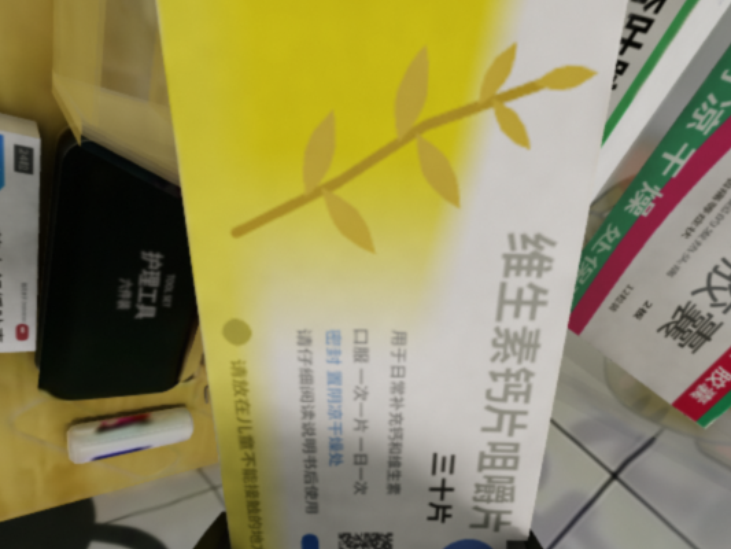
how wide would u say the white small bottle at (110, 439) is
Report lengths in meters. About 0.029 meters across.
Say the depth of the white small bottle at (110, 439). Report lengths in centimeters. It's about 32.6 centimeters away.
